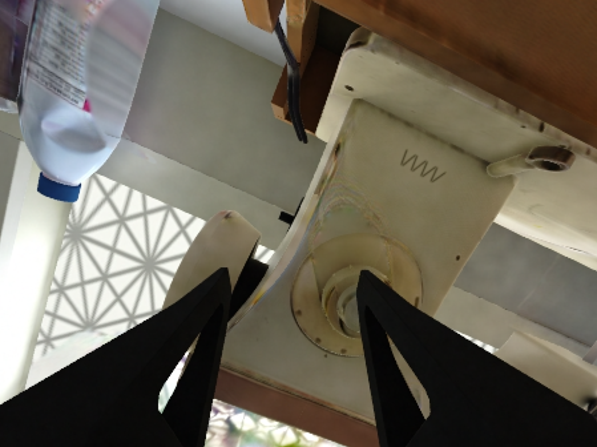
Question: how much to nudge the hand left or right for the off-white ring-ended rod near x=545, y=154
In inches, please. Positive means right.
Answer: 3.8

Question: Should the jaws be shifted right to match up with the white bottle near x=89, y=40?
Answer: No

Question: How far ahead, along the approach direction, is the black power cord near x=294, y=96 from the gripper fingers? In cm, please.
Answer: 12.3

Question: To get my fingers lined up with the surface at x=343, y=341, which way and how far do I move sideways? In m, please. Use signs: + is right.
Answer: 0.030

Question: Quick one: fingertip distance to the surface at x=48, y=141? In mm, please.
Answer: 289

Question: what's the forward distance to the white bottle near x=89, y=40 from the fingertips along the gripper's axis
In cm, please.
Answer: 21.1

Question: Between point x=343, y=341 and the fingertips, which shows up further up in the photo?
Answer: The fingertips

